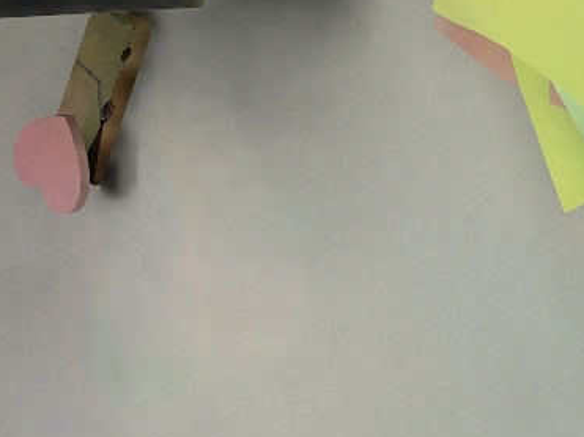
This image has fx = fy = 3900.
Question: How much distance separates the camera from point 569,2?
Answer: 60.7cm.

Question: Under 34cm from the camera, the pink heart clothespin clip at 62,148?
Answer: Nope.

Question: Quick one: depth of point 82,161?
Answer: 69.4cm.

